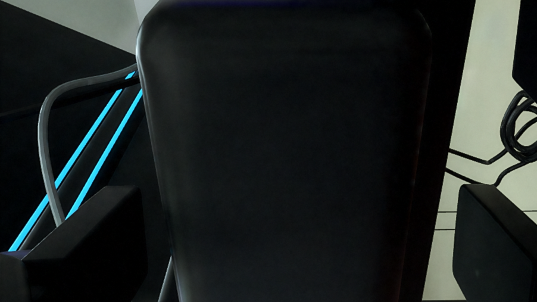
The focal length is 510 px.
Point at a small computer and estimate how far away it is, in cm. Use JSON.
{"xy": [302, 226], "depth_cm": 9.7}
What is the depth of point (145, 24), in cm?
8.0
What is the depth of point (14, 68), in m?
0.424
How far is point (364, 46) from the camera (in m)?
0.079
